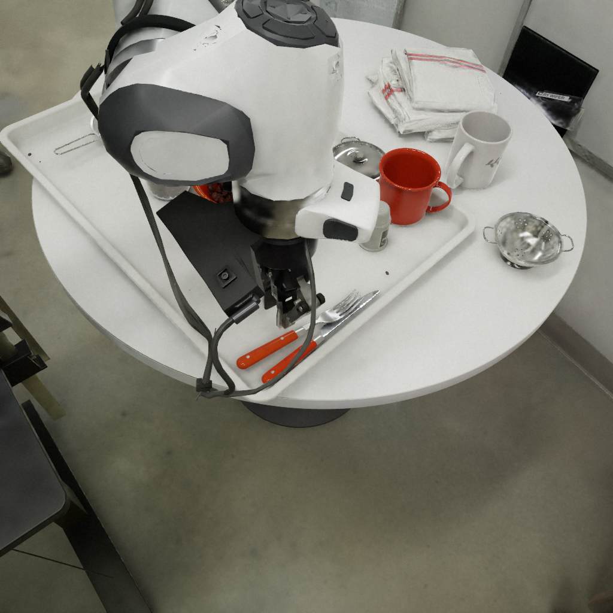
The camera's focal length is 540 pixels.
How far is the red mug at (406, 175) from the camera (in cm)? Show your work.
Real span ≈ 10.8 cm
Opposite edges: (394, 149), (424, 214)
Apparent span = sqrt((424 - 394)^2 + (214 - 149)^2) = 72 px
Distance = focal length * real span / apparent span = 540 * 10.8 / 72 = 81.0 cm
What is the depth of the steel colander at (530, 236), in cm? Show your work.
Real span ≈ 8.6 cm
Opposite edges: (500, 255), (552, 223)
Apparent span = sqrt((552 - 500)^2 + (255 - 223)^2) = 61 px
Distance = focal length * real span / apparent span = 540 * 8.6 / 61 = 76.1 cm
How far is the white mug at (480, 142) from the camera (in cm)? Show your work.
Real span ≈ 12.4 cm
Opposite edges: (466, 189), (491, 111)
Apparent span = sqrt((491 - 466)^2 + (189 - 111)^2) = 82 px
Distance = focal length * real span / apparent span = 540 * 12.4 / 82 = 81.7 cm
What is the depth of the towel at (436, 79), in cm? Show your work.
Real span ≈ 16.2 cm
Opposite edges: (401, 79), (489, 79)
Apparent span = 489 - 401 = 88 px
Distance = focal length * real span / apparent span = 540 * 16.2 / 88 = 99.4 cm
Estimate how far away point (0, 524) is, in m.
0.47
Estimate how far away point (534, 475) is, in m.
1.37
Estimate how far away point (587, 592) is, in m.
1.22
